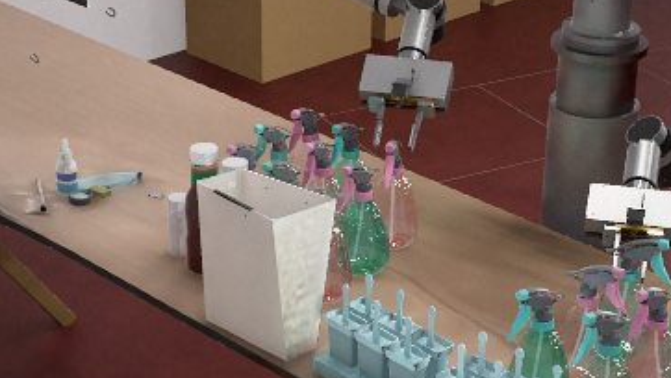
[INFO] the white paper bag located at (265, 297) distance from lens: 2.33 m
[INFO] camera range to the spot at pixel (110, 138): 3.09 m
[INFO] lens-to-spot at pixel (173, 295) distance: 2.53 m
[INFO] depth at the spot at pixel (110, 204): 2.83 m
